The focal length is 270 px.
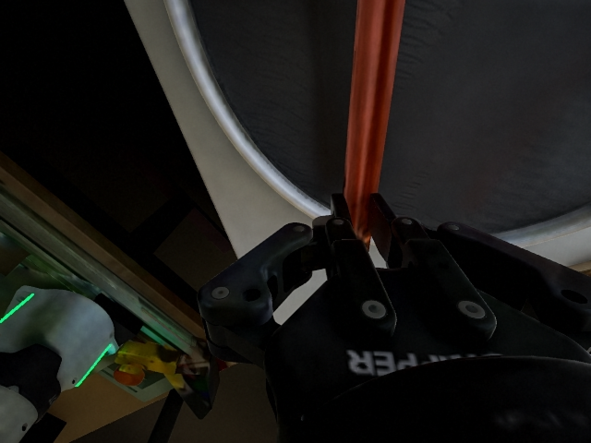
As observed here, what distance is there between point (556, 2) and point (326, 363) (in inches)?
10.20

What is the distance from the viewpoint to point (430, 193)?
0.23 meters

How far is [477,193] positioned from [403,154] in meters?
0.08

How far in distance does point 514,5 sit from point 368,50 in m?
0.13

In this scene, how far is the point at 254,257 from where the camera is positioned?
100mm

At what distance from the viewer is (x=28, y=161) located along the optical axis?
0.48m

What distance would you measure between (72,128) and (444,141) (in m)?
1.44

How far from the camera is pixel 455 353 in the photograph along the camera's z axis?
6.6 centimetres

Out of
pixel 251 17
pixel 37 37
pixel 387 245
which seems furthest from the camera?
pixel 37 37

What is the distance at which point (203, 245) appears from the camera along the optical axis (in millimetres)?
1377

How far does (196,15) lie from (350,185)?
6.17 inches

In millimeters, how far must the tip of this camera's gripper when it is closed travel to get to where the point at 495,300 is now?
96

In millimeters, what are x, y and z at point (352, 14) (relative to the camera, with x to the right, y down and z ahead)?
(38, -138, 177)

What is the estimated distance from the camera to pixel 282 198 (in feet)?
0.87

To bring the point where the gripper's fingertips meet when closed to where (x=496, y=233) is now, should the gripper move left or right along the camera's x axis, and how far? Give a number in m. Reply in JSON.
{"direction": "right", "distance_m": 0.150}

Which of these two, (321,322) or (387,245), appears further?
(387,245)

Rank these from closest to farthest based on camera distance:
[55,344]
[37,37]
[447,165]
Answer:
[447,165] < [55,344] < [37,37]

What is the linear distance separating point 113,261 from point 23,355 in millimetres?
171

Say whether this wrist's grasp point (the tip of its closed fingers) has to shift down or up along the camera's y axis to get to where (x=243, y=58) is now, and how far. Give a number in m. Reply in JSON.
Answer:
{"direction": "up", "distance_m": 0.108}

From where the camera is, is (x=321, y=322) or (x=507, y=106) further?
(x=507, y=106)

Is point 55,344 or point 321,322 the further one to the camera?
point 55,344

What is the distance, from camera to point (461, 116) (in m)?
0.20

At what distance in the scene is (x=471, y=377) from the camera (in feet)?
0.12

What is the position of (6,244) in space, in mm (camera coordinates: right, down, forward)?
(-518, 40, 477)

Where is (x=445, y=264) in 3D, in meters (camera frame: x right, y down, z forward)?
(0.049, 0.014, 0.086)

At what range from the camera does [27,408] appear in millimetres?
340

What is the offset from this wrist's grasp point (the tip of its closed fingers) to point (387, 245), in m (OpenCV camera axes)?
(0.007, 0.021, -0.038)
